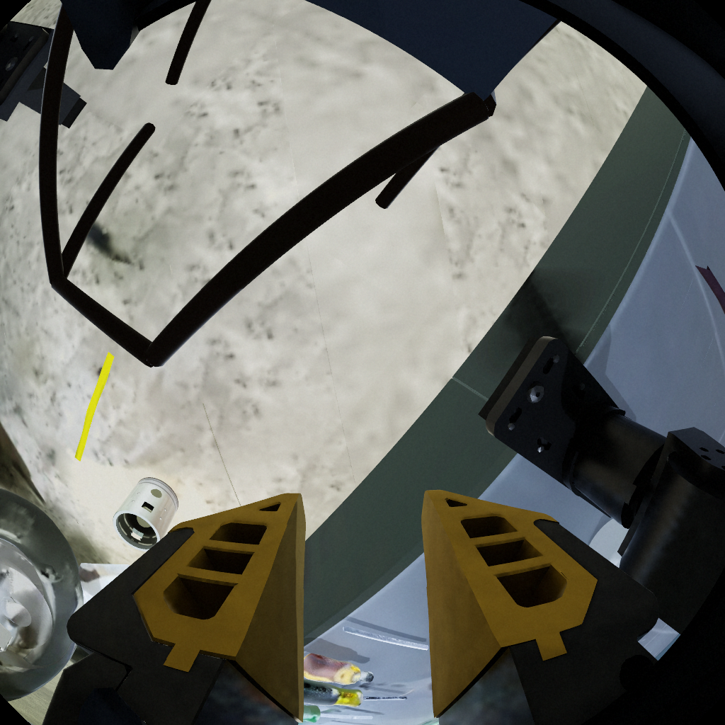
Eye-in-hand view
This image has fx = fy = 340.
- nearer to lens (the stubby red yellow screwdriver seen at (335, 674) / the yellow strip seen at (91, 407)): the stubby red yellow screwdriver
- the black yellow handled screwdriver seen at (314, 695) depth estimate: 23.7 cm
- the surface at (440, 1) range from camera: 8.7 cm
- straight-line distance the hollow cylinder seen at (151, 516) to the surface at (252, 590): 33.7 cm
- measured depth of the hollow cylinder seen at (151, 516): 28.0 cm
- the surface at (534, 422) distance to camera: 18.4 cm
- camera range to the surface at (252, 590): 4.3 cm
